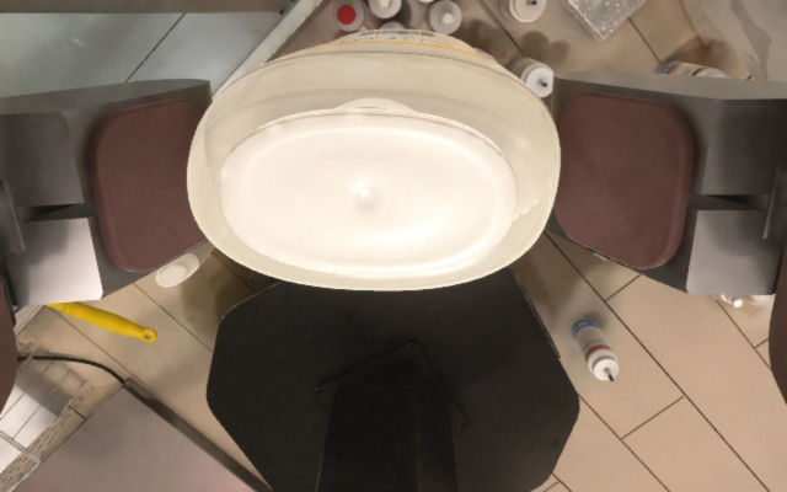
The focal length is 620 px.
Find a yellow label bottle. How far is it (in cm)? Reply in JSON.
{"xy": [370, 135], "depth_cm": 9.2}
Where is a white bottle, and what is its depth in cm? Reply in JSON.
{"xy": [450, 14], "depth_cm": 84.2}
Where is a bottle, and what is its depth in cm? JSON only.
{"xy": [592, 333], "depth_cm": 114.1}
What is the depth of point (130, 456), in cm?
129.8
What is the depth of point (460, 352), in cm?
93.8
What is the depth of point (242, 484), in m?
1.318
